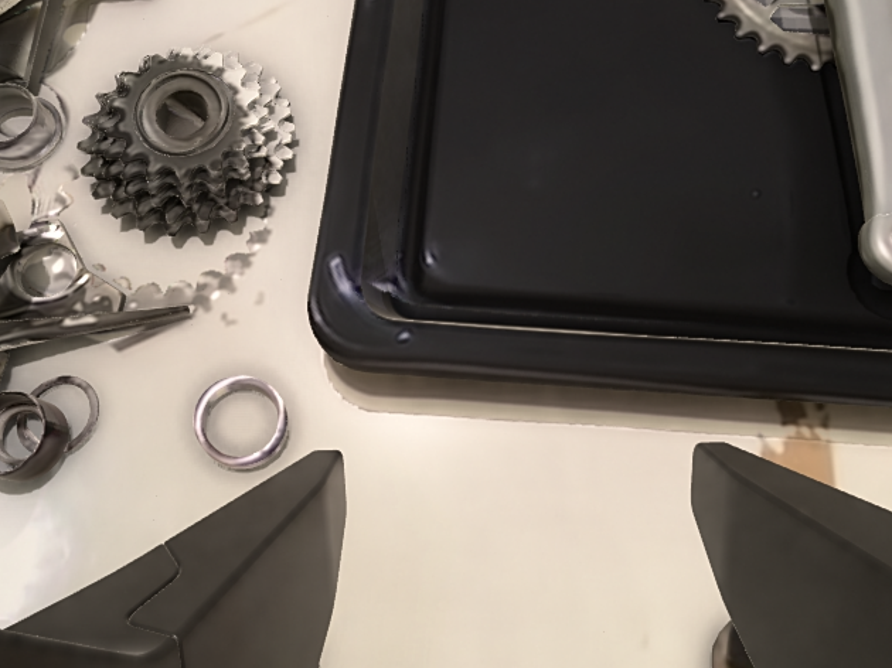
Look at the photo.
**Question:** How wide must the gripper open to fit around the metal ring at (221, 389)?
**Answer:** 1.4 inches

**Question:** Width of the grey freewheel cassette at (223, 116) please.
**Answer:** 3.7 inches

**Question:** please estimate depth for the metal bearing cup at (27, 469)
**Answer:** 11.2 inches

**Question:** I want to know how far the metal ring at (221, 389) is from the camera.
**Answer:** 11.9 inches

